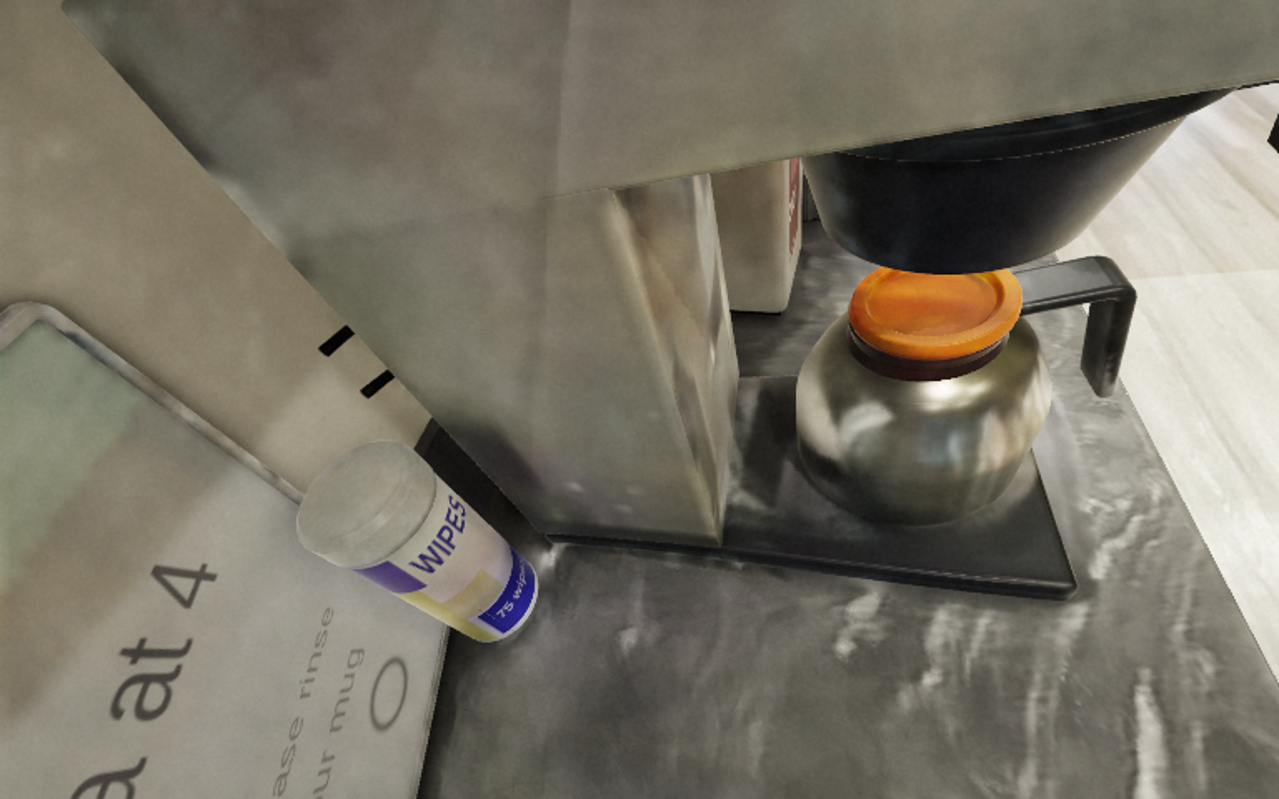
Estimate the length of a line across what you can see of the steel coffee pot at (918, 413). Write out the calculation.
Real span ≈ 23.0 cm
Edges: (796, 402), (1115, 384)
Span in the image = √((1115 − 796)² + (402 − 384)²) = 320 px
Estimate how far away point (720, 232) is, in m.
0.56
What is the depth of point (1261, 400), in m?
1.22
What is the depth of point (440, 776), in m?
0.39
